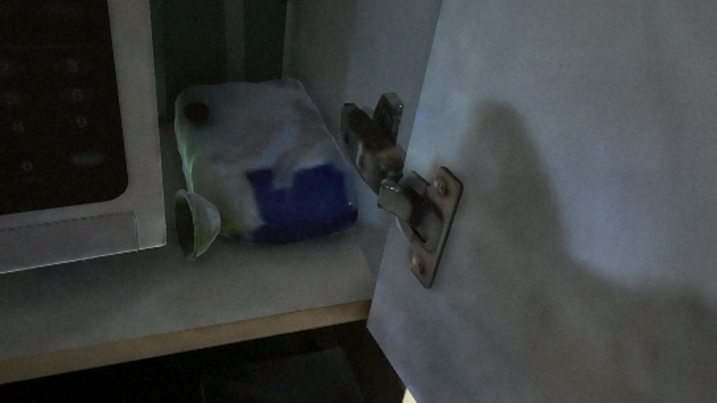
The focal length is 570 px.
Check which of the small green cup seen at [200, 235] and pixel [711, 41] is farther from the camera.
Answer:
small green cup seen at [200, 235]
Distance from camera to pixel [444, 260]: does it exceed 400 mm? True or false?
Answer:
False
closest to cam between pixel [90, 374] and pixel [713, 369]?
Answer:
pixel [713, 369]
